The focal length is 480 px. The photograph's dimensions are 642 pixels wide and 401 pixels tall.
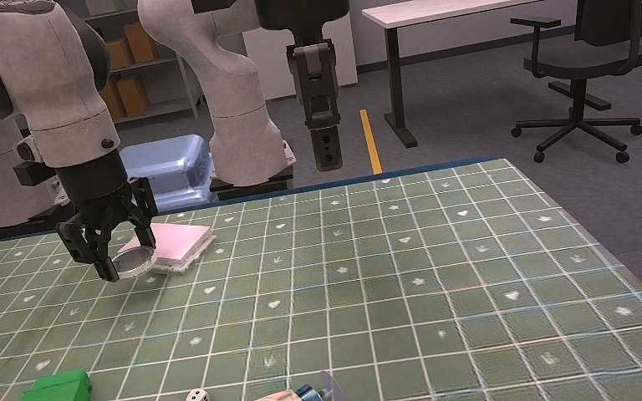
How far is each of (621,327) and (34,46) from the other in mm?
675

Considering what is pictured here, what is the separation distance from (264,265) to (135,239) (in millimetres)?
246

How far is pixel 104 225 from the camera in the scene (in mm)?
599

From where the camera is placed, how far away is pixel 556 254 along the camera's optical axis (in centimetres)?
61.5

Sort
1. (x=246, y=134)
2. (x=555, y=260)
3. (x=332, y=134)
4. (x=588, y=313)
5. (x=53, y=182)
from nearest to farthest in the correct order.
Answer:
(x=332, y=134) < (x=588, y=313) < (x=555, y=260) < (x=246, y=134) < (x=53, y=182)

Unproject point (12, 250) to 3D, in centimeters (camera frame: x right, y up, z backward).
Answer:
(-56.4, -9.1, -87.3)

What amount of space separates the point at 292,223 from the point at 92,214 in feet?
1.028

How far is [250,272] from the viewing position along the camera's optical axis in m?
0.689

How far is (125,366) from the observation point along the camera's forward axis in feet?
1.846

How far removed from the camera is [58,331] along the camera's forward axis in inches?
25.26

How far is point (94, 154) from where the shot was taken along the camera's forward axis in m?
0.554

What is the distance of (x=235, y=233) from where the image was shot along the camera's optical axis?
79.6 cm

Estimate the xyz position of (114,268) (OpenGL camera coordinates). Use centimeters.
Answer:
(-27.0, -8.9, -62.3)

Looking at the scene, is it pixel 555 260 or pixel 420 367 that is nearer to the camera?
pixel 420 367

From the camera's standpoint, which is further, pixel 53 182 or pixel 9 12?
pixel 53 182

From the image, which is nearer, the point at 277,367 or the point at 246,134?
the point at 277,367

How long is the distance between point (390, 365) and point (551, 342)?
0.549 feet

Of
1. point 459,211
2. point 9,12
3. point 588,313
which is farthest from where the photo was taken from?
point 459,211

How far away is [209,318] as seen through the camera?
0.614m

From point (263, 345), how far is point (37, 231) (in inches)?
26.39

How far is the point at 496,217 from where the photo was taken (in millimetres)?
712

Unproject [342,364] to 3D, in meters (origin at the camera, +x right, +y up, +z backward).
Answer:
(0.023, -0.176, -0.512)

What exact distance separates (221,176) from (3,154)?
0.419 metres
